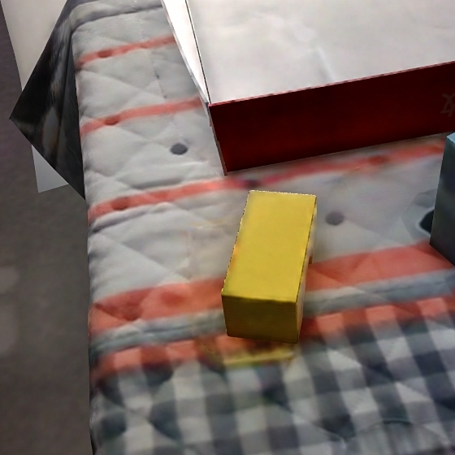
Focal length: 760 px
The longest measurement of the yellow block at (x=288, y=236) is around six centimetres.
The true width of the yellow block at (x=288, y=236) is three centimetres.
